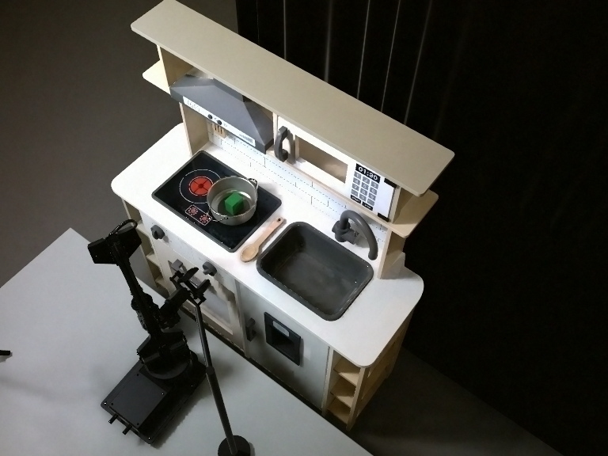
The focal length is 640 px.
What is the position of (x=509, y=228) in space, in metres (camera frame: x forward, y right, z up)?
(2.225, 0.712, -0.001)

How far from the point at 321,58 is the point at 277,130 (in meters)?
1.211

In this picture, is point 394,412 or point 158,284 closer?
point 394,412

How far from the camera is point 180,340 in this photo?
1.366m

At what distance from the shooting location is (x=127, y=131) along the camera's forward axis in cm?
244.8

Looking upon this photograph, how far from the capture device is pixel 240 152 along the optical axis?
1.643 m

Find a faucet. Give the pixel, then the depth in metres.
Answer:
[346,234], 1.505 metres

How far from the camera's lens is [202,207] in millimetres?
1582

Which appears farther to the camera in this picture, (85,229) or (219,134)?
(85,229)

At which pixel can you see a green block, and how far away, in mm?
(233, 207), 1545 mm

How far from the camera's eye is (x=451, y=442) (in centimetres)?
182.9

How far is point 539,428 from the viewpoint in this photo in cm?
184.8

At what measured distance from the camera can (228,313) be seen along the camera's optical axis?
1.785m

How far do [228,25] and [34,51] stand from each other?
81.8cm

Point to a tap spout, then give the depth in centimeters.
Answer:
(370, 237), 139.8 centimeters

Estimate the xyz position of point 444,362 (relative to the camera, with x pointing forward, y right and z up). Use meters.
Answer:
(1.954, 0.428, -0.409)

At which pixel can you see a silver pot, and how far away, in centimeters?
(222, 192), 160.0 centimeters

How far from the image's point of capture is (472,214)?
88.74 inches

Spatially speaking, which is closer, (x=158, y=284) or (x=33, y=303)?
(x=33, y=303)

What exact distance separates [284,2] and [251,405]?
143.3 centimetres

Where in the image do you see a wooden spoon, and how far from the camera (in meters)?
(248, 252), 1.512 meters

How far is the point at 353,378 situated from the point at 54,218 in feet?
4.143
